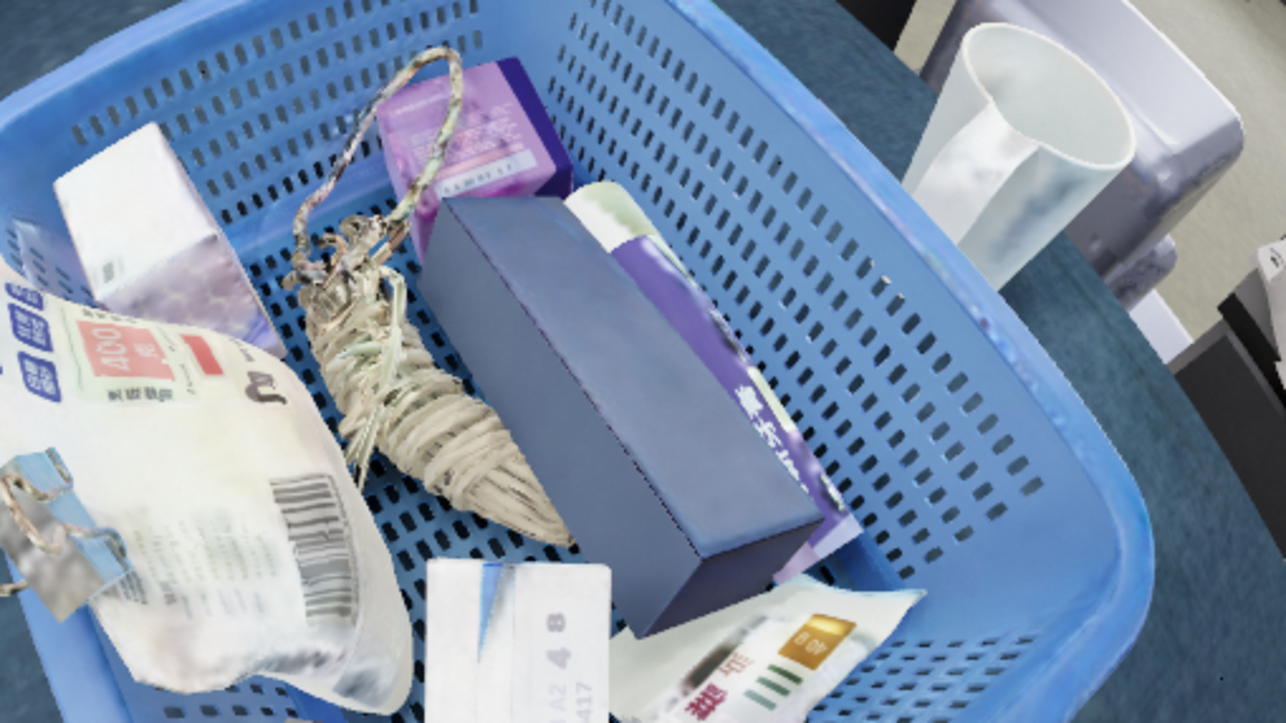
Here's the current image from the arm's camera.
Query: From this photo, how wide is the dark blue box at (640,415)? [millimetres]
Result: Approximately 63 mm.
